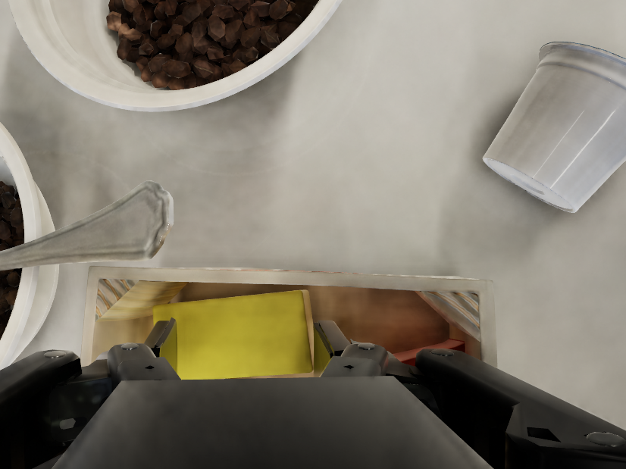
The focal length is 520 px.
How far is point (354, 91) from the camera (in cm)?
23.5
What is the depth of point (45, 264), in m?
0.182
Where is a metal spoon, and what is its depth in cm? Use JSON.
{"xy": [98, 241], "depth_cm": 16.4}
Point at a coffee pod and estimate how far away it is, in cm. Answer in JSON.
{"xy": [551, 164], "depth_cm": 17.6}
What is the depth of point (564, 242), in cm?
20.4
